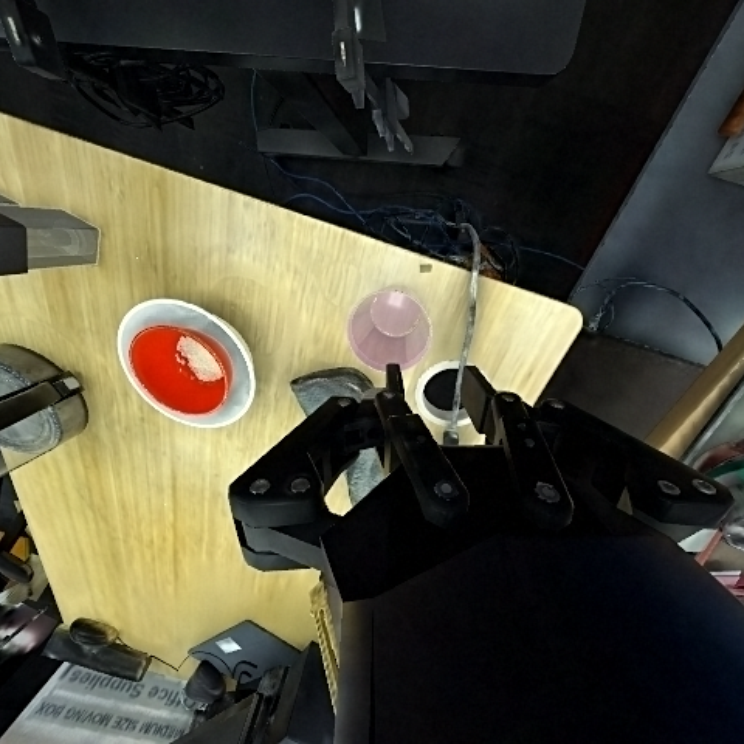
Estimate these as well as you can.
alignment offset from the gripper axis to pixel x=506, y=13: 7 cm to the right, then 24 cm up
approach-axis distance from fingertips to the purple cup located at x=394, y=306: 17 cm
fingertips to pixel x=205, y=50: 18 cm to the left, then 23 cm up, then 19 cm forward
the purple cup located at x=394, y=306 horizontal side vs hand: left
